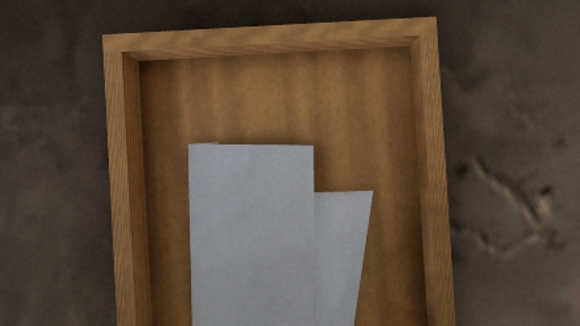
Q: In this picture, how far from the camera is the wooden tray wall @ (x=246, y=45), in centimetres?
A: Looks like 18 centimetres.
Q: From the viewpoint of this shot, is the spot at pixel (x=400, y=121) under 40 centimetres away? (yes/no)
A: yes
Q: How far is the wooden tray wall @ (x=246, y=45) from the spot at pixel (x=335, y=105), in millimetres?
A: Around 50 millimetres, point to point.
